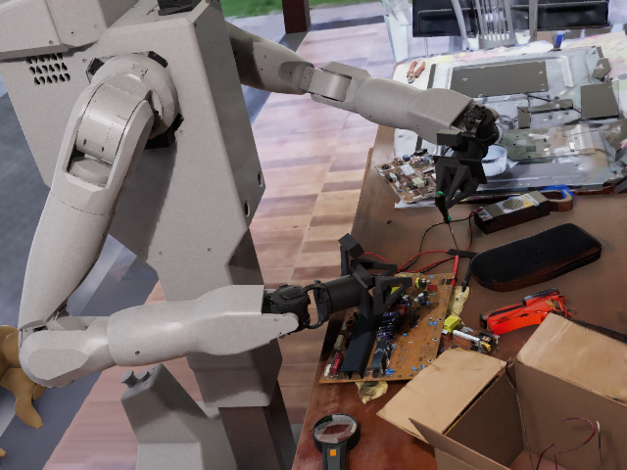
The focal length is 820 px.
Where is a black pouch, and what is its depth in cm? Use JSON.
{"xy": [499, 261], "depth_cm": 174.6}
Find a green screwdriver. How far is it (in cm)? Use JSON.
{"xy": [447, 220], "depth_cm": 162.3}
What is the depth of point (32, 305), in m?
1.402
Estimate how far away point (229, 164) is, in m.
1.511
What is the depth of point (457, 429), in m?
1.178
